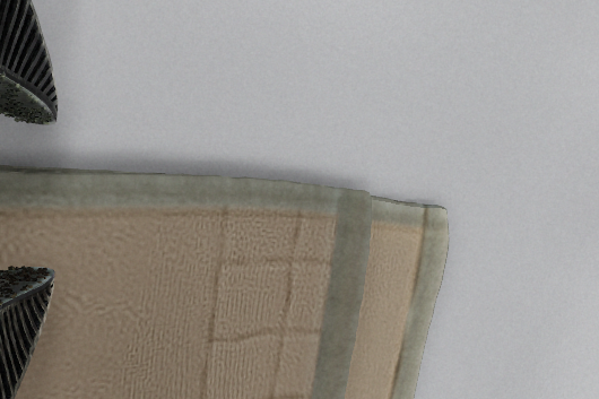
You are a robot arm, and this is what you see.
The up/down move of the end effector in its own frame that lines it up with the surface at (86, 132) is 0.02 m up.
As shown by the wrist cam, the gripper reaches the surface at (407, 292) in aim by moving down.
Measured left/right from the fingertips, the surface at (407, 292) sits 0.10 m right.
Depth-wise, along the approach, the surface at (86, 132) lies in front of the fingers by 0.04 m.
Along the gripper's pointing direction, the surface at (407, 292) lies ahead of the fingertips by 0.15 m.
